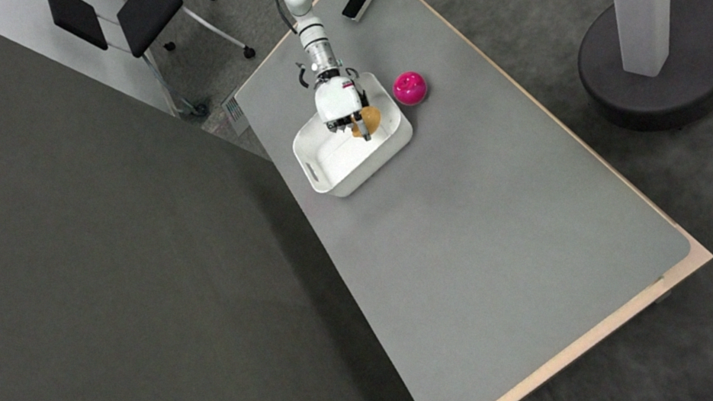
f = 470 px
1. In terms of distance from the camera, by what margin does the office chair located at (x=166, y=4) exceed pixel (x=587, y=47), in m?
1.00
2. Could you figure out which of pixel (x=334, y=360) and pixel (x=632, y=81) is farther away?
pixel (x=632, y=81)
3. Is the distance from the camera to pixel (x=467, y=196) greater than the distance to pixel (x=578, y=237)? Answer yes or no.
yes
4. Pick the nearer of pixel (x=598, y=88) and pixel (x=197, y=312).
pixel (x=197, y=312)
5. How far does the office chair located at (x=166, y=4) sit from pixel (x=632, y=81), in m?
2.27
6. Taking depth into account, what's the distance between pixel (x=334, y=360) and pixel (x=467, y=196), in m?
0.56
